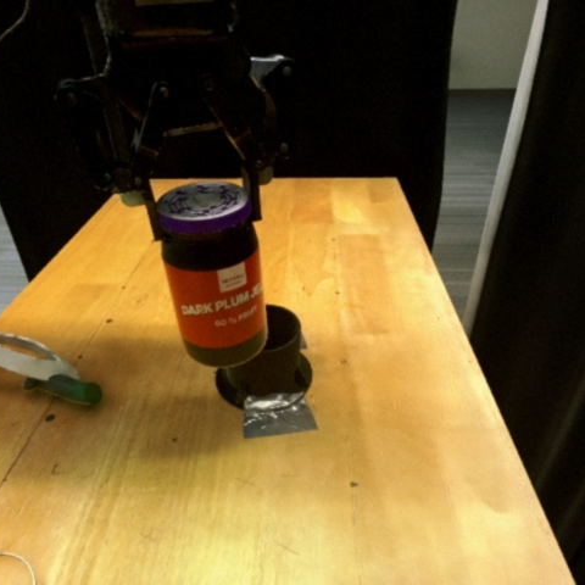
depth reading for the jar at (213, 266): 30.9 cm
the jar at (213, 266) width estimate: 6.8 cm
